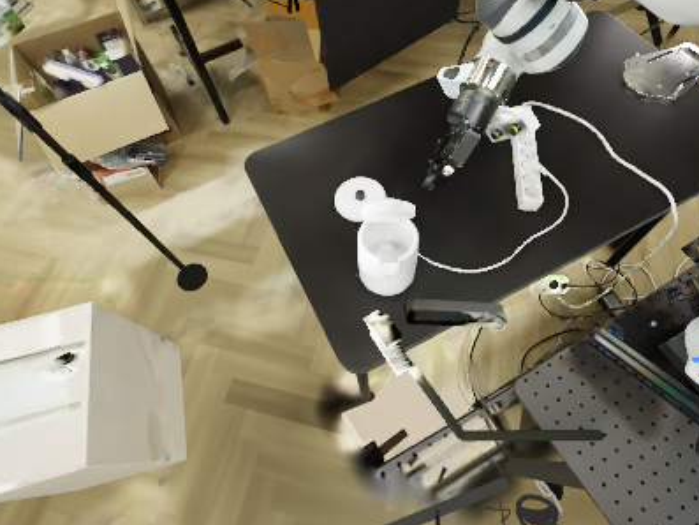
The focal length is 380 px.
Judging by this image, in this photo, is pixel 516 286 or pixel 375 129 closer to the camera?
pixel 516 286

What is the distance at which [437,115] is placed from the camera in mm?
1120

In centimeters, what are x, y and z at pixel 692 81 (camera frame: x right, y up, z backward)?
(99.3, 51.7, -107.6)

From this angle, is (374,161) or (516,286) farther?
(374,161)

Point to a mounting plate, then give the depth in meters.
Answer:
(652, 85), 1.082 meters

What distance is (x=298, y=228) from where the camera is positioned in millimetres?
985

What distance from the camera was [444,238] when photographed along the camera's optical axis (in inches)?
36.94

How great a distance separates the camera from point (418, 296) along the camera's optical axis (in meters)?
0.876

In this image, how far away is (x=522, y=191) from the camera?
0.937m

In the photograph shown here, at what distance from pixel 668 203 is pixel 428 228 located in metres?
0.600

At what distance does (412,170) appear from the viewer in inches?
40.91

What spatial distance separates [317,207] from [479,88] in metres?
0.490

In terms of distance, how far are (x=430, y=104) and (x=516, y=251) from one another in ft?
1.738

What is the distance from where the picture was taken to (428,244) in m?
0.935

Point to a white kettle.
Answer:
(388,252)

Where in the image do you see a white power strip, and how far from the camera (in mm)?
(523, 182), 946 mm

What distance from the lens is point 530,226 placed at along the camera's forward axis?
0.935 metres

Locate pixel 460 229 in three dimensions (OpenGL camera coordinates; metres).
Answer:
(0.287, 0.082, -0.946)

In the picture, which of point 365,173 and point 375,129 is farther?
point 375,129

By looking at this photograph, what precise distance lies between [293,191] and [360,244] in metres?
0.355
